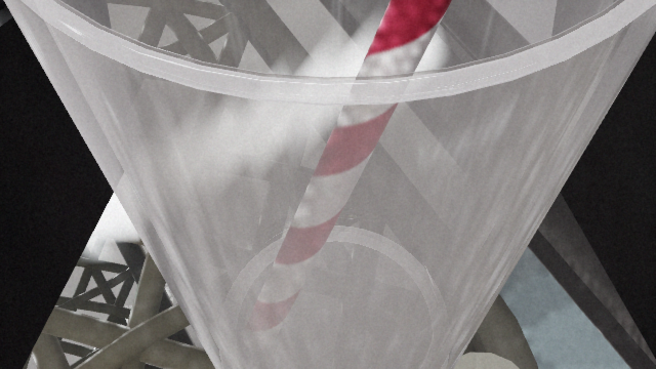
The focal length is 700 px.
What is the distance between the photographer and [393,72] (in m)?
0.087

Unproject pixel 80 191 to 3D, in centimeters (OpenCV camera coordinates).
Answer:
(-2.8, 0.1, 7.9)

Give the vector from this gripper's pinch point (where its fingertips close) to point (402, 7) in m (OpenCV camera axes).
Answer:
(0.008, -0.003, -0.012)

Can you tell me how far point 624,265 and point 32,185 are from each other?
0.191 feet

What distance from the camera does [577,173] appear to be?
8.3cm

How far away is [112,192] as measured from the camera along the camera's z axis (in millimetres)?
90

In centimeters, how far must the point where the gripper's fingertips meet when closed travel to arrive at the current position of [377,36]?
0.9

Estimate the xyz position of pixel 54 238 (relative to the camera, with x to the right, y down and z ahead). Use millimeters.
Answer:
(-28, 5, 71)

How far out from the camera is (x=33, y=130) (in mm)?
66

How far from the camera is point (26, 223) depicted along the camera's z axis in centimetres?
6.5

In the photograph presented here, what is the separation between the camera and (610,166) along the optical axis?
0.239 feet

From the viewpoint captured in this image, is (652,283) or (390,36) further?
(390,36)

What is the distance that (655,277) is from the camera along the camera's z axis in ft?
0.207

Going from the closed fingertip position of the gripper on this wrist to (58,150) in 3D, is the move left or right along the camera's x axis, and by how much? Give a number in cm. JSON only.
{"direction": "left", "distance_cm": 2.9}

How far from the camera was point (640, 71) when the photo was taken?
66 mm

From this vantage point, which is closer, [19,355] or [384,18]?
[19,355]

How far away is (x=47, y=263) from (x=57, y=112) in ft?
0.052

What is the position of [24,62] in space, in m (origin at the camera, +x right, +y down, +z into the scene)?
(-0.028, -0.011, 0.064)

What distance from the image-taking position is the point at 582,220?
81mm

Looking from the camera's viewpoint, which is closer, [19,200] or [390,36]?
[19,200]

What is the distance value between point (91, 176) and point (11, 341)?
1.01 inches
